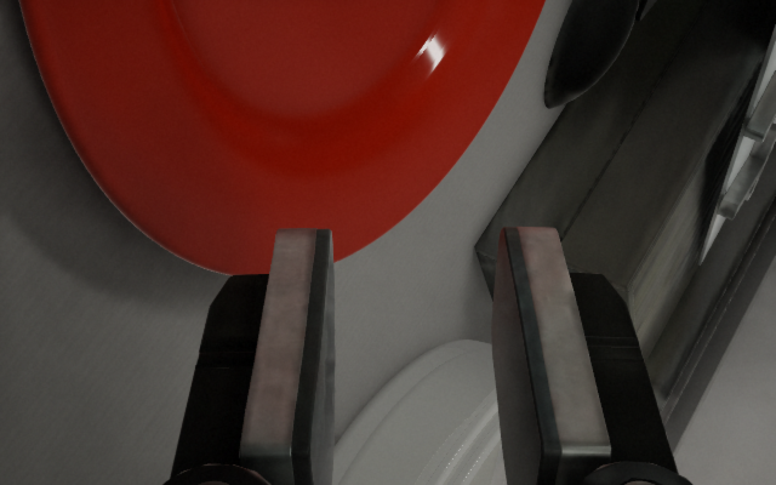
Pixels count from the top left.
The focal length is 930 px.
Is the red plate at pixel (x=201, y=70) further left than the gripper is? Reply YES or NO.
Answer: YES
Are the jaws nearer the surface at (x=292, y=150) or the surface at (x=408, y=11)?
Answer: The surface at (x=292, y=150)
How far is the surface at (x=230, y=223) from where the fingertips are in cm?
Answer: 16.2 cm
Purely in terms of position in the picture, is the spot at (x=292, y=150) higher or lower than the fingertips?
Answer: Higher
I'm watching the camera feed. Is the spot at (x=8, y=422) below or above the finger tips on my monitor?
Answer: Below
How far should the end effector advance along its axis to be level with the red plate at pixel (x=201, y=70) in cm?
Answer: 14.3 cm
